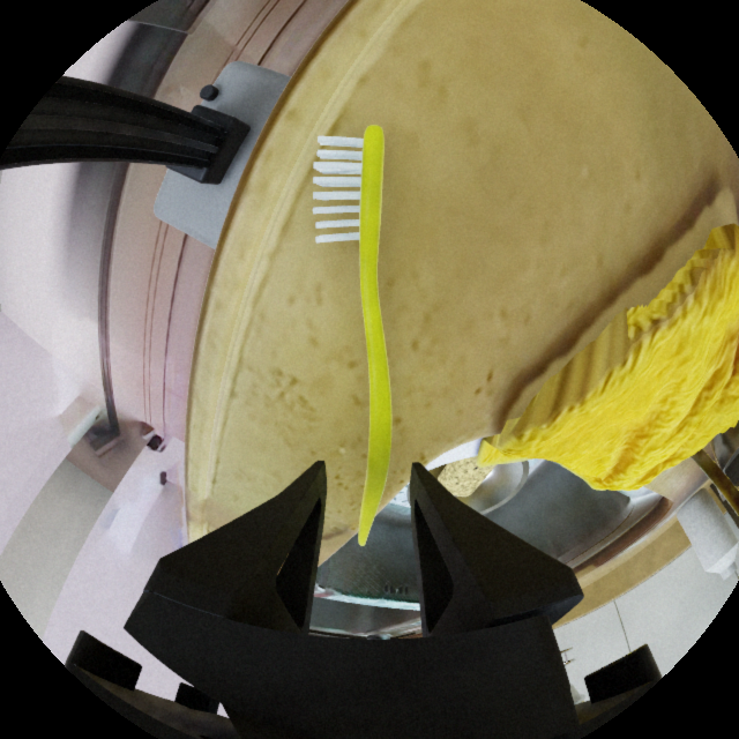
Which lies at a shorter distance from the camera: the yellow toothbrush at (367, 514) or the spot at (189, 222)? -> the yellow toothbrush at (367, 514)
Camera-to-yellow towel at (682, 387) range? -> 7.2 centimeters
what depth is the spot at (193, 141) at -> 33.2 centimeters
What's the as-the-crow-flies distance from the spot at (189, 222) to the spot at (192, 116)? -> 31.7 centimeters
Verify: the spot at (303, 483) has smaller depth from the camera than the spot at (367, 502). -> yes
